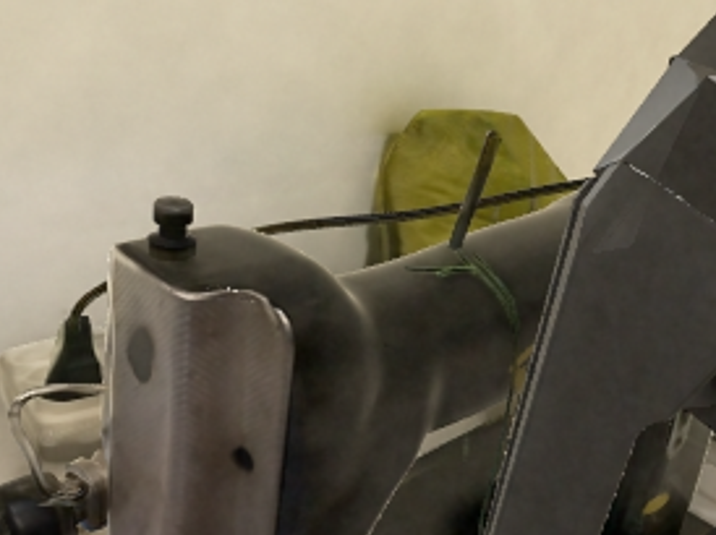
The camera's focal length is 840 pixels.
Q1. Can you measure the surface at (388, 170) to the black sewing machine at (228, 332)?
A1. about 45.4cm

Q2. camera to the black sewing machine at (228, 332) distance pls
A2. about 19.6cm

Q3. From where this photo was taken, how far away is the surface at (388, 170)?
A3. about 63.8cm

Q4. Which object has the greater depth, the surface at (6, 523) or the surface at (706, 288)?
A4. the surface at (6, 523)

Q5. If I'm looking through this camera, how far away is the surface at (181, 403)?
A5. about 20.0cm

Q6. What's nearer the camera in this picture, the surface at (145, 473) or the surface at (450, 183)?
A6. the surface at (145, 473)

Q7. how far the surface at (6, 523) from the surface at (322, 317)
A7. about 10.2cm

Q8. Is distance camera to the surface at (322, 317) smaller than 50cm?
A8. yes

